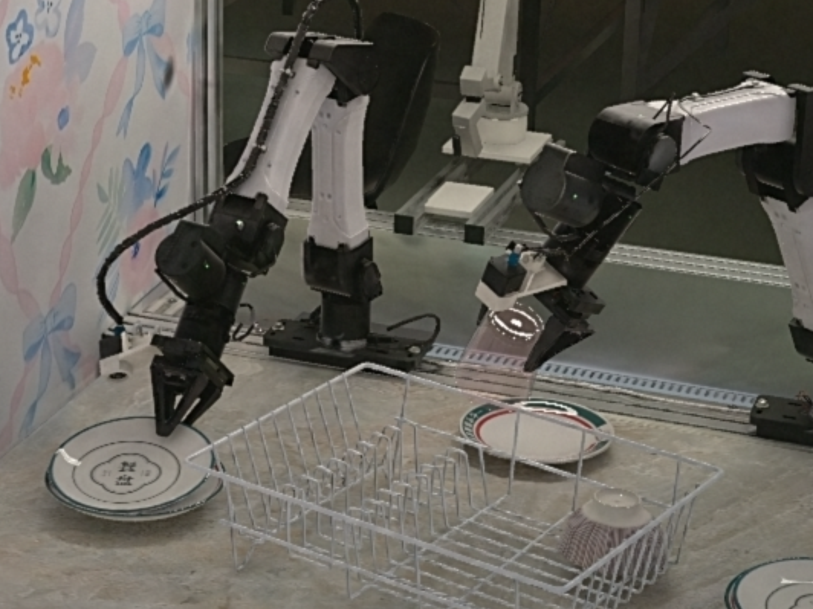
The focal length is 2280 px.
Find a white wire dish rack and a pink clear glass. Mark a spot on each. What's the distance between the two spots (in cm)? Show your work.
White wire dish rack: at (318, 509), depth: about 219.5 cm
Pink clear glass: at (479, 368), depth: about 234.0 cm
Difference in the image plane: about 20.4 cm
Depth difference = 234.0 - 219.5 = 14.5 cm
Total distance = sqrt(difference in the image plane^2 + depth difference^2) = sqrt(20.4^2 + 14.5^2) = 25.0 cm
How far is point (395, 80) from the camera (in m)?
4.169
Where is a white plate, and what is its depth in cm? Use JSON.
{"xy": [86, 460], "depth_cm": 248.7}
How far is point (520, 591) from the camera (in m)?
2.285
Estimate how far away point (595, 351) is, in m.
2.888
